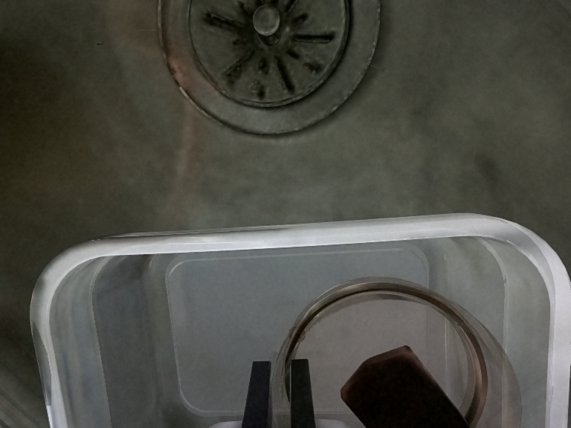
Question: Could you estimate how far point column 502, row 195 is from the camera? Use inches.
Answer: 6.1 inches.

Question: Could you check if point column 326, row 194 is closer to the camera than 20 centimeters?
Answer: yes

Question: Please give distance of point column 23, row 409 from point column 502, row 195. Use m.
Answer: They're about 0.294 meters apart.

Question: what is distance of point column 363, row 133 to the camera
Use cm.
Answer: Point column 363, row 133 sits about 15.8 centimeters away.

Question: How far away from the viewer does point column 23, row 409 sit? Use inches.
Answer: Depth: 7.0 inches.

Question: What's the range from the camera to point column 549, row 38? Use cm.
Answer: I'd say 14.2 centimeters.

